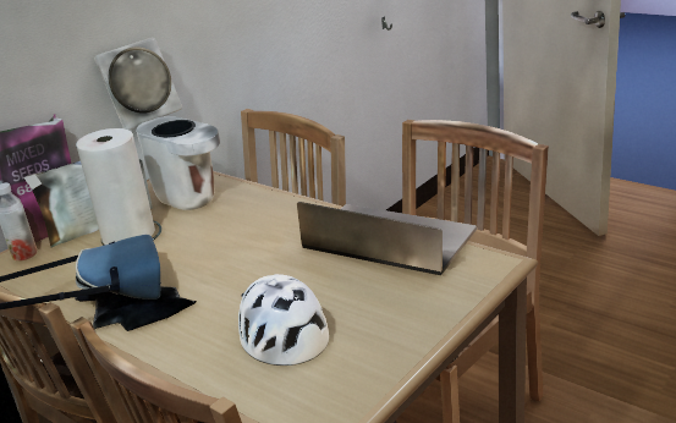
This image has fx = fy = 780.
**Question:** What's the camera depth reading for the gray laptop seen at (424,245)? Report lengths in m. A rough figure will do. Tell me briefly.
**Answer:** The camera is separated from the gray laptop seen at (424,245) by 1.8 m.

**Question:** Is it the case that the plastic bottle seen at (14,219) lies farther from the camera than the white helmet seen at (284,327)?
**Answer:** yep

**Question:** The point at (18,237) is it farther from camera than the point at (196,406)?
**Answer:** yep

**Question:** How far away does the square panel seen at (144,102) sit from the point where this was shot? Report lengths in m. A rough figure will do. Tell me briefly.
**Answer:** The square panel seen at (144,102) sits 2.3 m from the camera.

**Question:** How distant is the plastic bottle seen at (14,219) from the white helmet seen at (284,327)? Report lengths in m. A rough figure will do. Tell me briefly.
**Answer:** The white helmet seen at (284,327) and the plastic bottle seen at (14,219) are 0.9 m apart.

